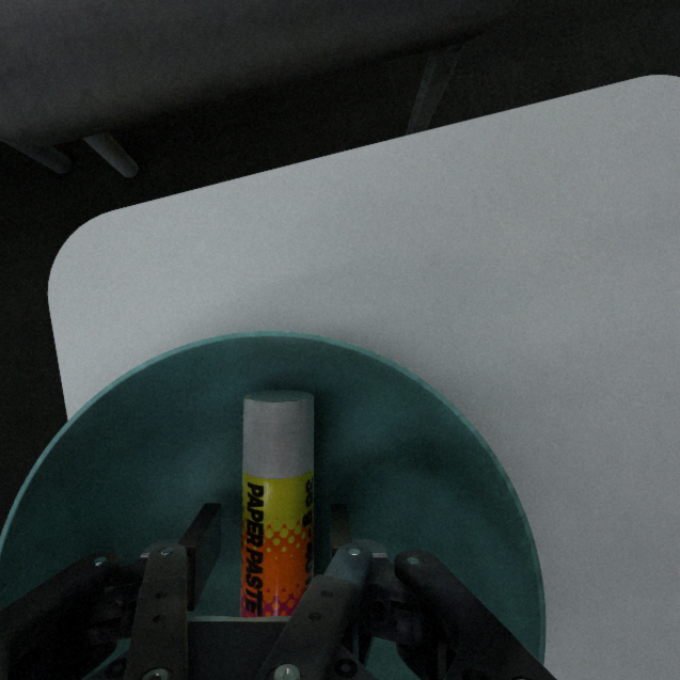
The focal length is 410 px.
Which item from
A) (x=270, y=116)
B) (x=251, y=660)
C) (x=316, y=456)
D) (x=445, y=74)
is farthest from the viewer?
(x=270, y=116)

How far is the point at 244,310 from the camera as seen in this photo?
20.0 cm

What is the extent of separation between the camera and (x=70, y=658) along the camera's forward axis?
0.13 metres

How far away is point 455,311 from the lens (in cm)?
20.4

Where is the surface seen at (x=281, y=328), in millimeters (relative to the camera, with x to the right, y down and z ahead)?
(-30, -9, 201)

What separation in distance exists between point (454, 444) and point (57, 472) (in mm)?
140

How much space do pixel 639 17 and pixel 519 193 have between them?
103.9cm

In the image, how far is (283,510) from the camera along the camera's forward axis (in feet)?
0.54

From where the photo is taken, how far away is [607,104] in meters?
0.20

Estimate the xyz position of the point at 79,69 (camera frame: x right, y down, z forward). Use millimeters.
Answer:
(-269, -281, 379)

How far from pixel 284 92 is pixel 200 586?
2.923 feet

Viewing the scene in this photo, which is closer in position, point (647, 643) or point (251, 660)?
point (251, 660)

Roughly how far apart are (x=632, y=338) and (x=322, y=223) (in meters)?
0.16

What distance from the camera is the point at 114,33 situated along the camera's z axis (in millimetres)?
372

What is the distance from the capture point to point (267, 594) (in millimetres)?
167

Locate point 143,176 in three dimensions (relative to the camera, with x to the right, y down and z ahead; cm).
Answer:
(-40.8, -34.5, 79.6)

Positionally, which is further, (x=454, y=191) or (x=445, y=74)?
(x=445, y=74)

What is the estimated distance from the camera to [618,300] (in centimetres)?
20.8

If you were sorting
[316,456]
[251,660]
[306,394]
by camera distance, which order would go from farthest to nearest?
[316,456] → [306,394] → [251,660]

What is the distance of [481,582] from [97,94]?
0.52 metres

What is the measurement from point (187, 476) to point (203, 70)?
41.2 cm

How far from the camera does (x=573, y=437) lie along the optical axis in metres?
0.21
